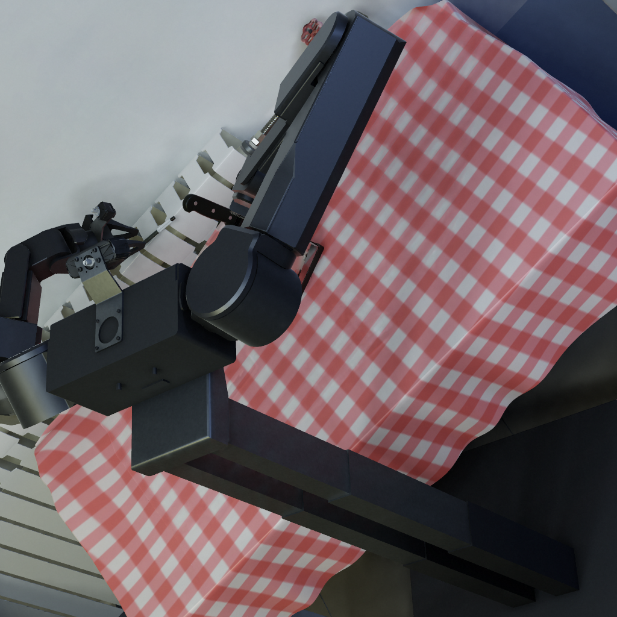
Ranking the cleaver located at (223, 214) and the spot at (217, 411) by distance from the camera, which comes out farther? The cleaver located at (223, 214), by depth.
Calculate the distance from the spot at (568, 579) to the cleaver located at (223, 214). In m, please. approx 0.91 m
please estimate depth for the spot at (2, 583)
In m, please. It's roughly 3.35 m from the lens.
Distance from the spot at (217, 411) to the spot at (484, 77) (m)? 0.90 m
